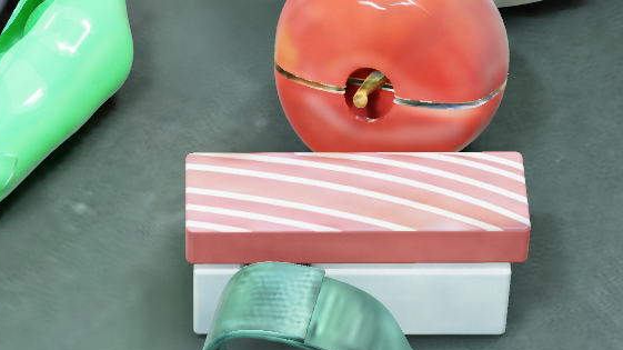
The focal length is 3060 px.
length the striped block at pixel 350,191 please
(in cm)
7.5 cm
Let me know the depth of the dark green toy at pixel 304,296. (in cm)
64.4 cm
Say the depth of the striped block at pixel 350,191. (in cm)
67.4 cm
